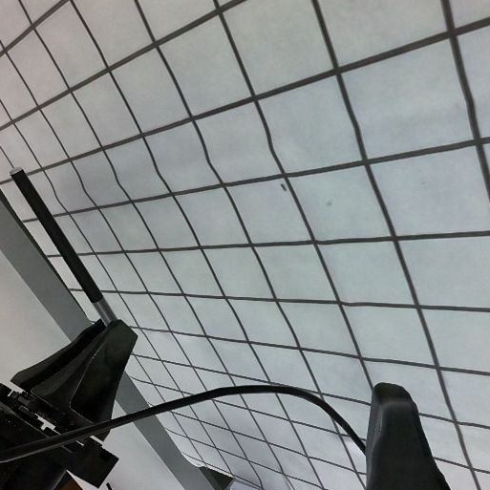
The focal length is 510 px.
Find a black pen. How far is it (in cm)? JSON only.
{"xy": [91, 284], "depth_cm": 34.3}
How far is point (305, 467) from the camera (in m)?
0.429
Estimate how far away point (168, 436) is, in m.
0.674
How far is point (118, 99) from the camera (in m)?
0.296
